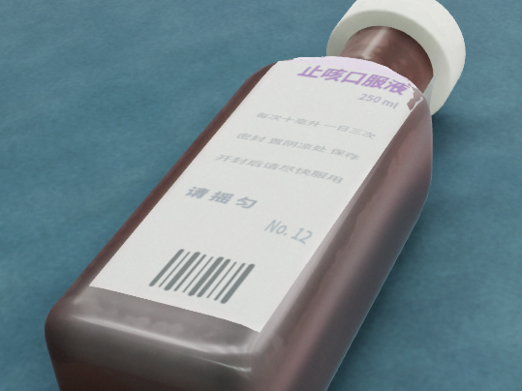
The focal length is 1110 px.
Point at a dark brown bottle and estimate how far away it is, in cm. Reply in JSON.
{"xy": [304, 183], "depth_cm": 25.9}
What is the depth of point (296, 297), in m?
0.232
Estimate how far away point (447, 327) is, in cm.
28.0
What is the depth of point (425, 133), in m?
0.293
